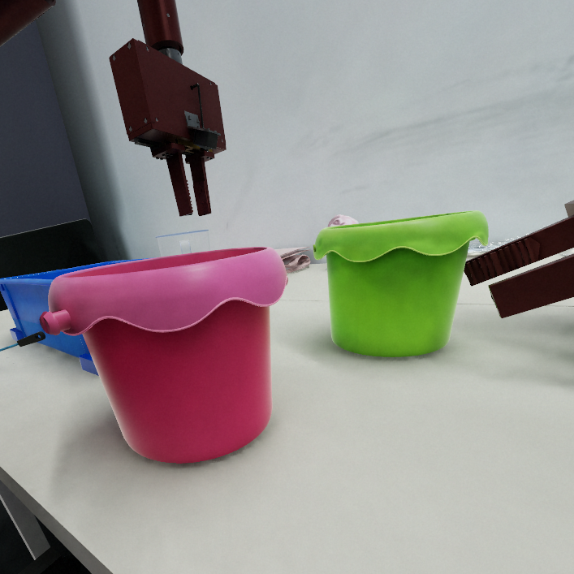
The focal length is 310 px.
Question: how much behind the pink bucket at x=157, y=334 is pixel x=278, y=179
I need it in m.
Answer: 0.812 m

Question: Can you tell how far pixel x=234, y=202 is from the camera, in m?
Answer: 0.997 m

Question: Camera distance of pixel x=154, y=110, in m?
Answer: 0.402 m

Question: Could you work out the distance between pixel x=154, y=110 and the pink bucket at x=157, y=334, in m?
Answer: 0.374 m

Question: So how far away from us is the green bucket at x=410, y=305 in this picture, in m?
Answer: 0.242 m

